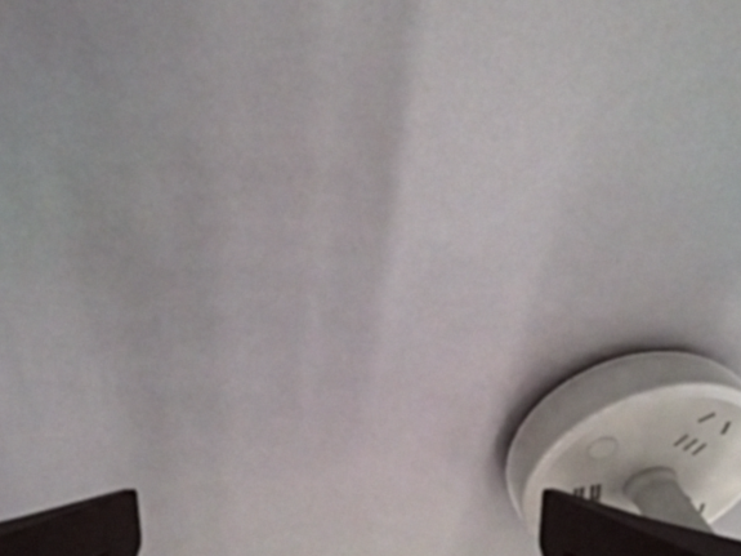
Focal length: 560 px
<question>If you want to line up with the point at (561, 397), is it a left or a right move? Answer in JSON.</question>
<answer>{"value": "right"}</answer>
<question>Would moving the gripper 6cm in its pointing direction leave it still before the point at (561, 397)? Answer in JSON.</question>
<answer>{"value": true}</answer>
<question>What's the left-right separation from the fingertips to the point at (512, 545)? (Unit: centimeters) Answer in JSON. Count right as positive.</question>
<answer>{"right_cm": 9.2}</answer>
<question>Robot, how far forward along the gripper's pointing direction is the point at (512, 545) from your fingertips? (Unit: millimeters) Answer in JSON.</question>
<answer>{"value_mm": 174}</answer>
